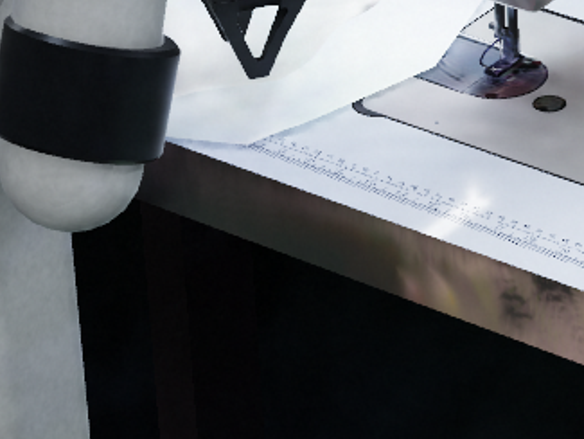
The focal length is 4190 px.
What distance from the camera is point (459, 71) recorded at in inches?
111.91

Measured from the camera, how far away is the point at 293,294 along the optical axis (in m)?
4.04

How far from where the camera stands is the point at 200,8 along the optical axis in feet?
9.60

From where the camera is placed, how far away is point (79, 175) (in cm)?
221.1

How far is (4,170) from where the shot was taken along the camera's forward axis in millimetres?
2231

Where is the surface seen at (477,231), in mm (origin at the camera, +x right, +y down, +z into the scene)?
(117, 7, 2666)

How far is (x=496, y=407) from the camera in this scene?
151.68 inches

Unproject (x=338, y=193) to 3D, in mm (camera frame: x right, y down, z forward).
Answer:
(30, -17, 2715)

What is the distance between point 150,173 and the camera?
281.1 cm

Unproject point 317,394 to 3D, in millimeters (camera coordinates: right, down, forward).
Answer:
(23, 162, 3886)

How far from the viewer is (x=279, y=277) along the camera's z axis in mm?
4063

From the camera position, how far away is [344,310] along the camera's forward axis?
13.147ft
